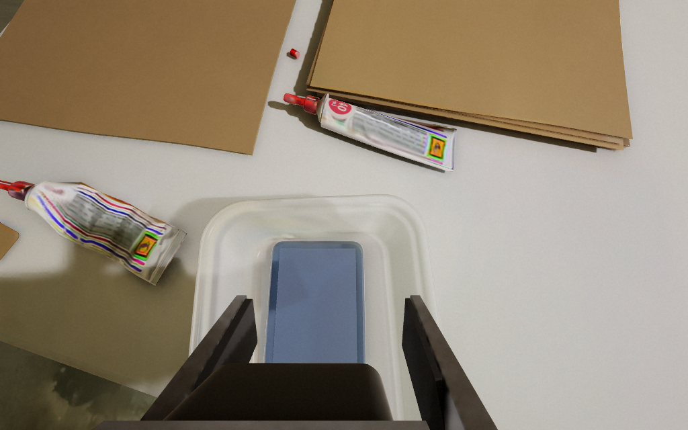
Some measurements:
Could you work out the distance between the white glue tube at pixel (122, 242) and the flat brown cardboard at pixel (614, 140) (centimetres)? 37.4
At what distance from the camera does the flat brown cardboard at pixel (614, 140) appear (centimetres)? 20.6
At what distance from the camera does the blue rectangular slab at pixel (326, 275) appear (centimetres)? 18.2
